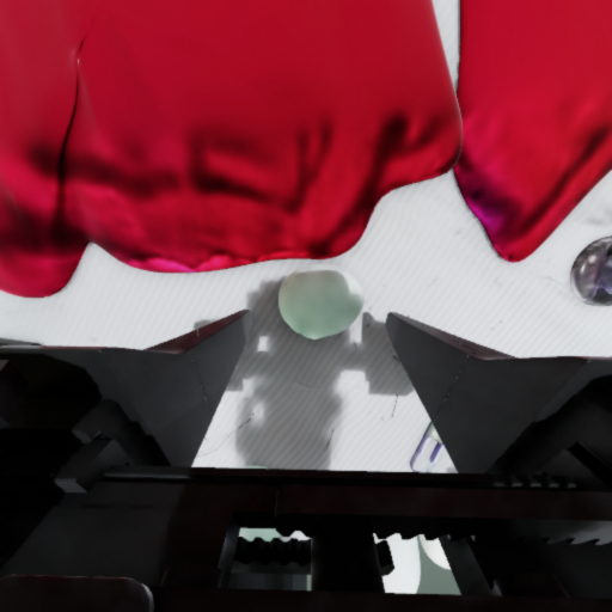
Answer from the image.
Prompt: What's the camera depth reading for the cotton ball at 304,295, in centimetres?
Response: 11.8 centimeters

Prompt: I'd like to know the distance between the cotton ball at 304,295 and point 188,598. (Unit: centimetres)
Response: 10.9 centimeters

Prompt: Point 2,305 to point 374,288, how far, in centimetres?
Response: 32.8 centimeters

